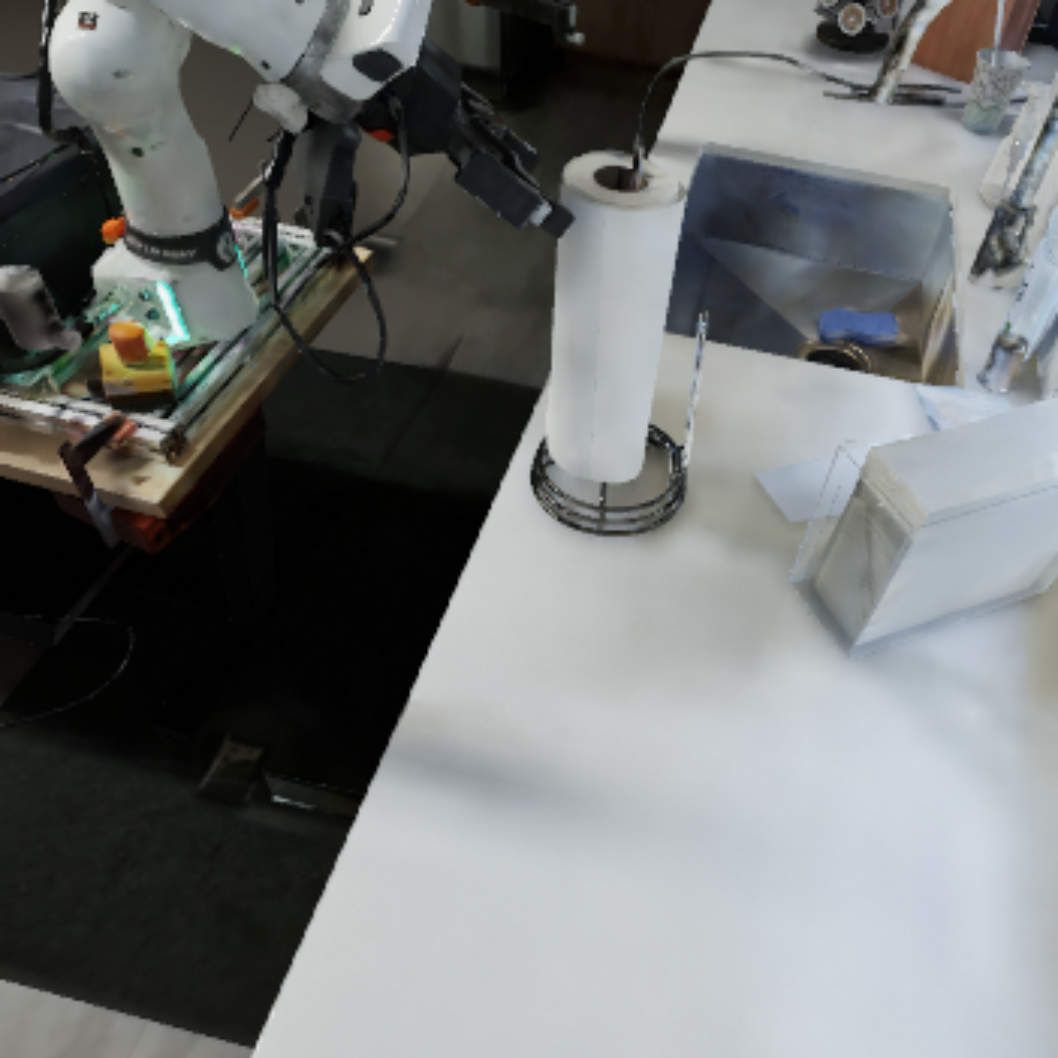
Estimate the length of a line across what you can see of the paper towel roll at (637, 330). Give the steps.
Actual size: about 25.1 cm
Endpoints: (622, 151), (646, 436)
Apparent size = sqrt((646 - 622)^2 + (436 - 151)^2) = 286 px
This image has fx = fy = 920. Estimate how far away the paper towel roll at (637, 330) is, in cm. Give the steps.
Distance from the camera = focal length * actual size / apparent size = 920 * 25.1 / 286 = 80.7 cm
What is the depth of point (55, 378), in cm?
118.4
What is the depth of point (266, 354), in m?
1.276
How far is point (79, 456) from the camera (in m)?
1.040
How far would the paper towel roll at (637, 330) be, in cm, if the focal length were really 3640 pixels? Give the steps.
Distance from the camera = focal length * actual size / apparent size = 3640 * 25.1 / 286 = 319.5 cm
